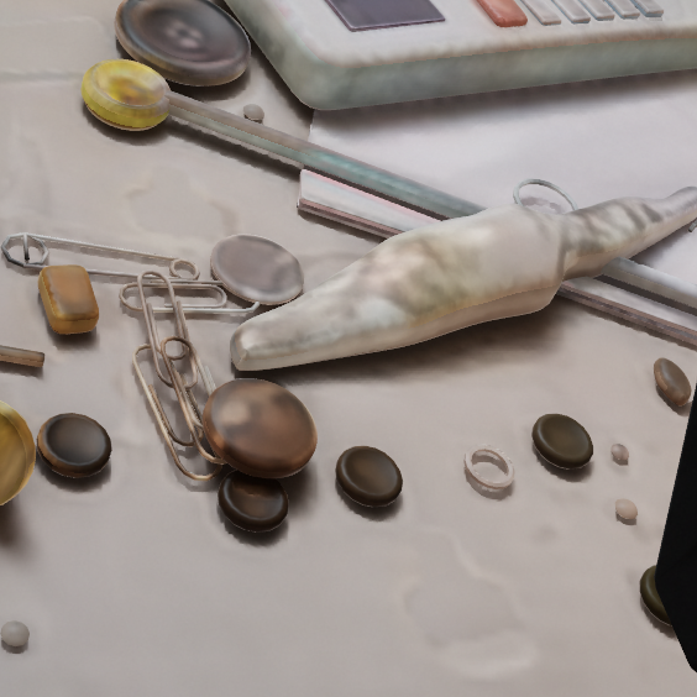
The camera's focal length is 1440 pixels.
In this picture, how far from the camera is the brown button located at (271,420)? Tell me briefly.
The camera sees the brown button located at (271,420) at a depth of 25.2cm.
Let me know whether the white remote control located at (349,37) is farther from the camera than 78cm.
No
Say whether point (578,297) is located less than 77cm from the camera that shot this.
Yes
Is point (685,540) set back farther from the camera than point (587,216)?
No
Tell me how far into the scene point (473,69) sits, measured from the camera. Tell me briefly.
In camera coordinates, point (473,69) has a depth of 34.6cm.
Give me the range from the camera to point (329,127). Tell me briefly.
In this image, the depth of point (329,127) is roughly 32.7cm.
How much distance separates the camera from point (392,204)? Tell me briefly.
Along the camera's viewing axis, point (392,204) is 31.2cm out.
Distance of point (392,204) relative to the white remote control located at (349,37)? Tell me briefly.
Between the white remote control located at (349,37) and point (392,204), the distance is 4.2cm.
